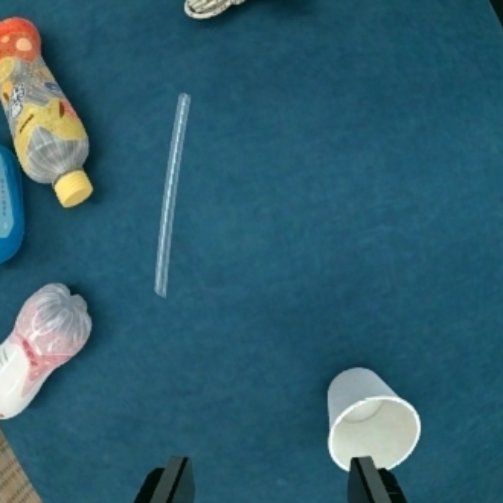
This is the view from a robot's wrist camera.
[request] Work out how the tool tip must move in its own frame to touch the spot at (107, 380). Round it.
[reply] left 0.17 metres / down 0.06 metres / forward 0.21 metres
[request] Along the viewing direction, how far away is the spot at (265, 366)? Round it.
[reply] 0.33 metres
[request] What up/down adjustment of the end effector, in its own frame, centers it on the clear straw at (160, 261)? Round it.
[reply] up 0.06 metres
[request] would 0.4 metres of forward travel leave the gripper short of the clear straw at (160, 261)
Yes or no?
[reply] no
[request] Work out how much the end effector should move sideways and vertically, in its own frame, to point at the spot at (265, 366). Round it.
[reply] left 0.01 metres / down 0.04 metres
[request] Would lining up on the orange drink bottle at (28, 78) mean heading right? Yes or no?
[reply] no
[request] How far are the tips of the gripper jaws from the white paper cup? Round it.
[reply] 0.24 metres
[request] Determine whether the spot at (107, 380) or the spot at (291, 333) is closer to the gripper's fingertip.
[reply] the spot at (291, 333)
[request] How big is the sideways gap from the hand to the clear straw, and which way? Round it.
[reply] left 0.10 metres
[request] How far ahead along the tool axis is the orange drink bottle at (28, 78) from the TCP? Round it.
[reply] 0.15 metres
